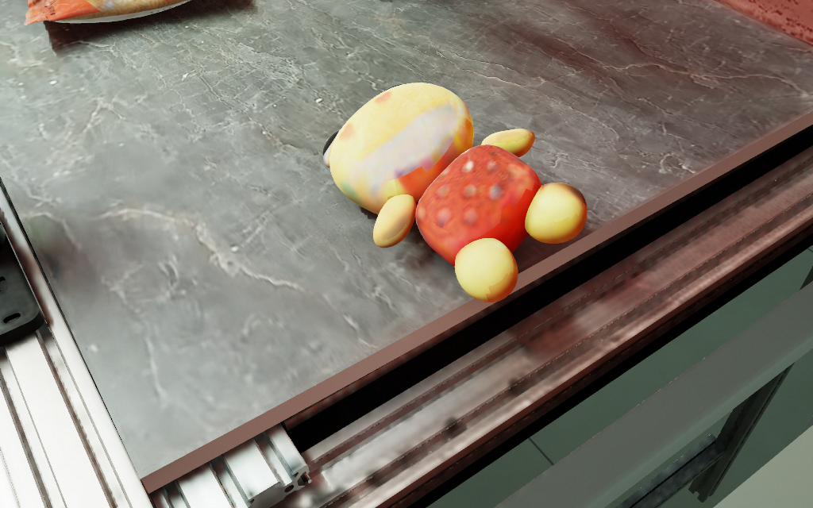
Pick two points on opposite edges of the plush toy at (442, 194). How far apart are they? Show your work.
Real size ~ 12.8 cm
Edge pixels: (382, 247), (517, 129)
Size in pixels = sqrt((517 - 382)**2 + (247 - 129)**2) = 179 px
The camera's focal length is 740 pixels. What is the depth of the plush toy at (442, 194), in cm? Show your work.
Depth = focal length * real size / size in pixels = 740 * 12.8 / 179 = 52.9 cm
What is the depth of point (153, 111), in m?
0.670
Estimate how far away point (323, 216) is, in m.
0.570
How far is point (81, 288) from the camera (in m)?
0.523
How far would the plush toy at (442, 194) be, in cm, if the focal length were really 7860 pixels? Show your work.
Depth = focal length * real size / size in pixels = 7860 * 12.8 / 179 = 562.1 cm
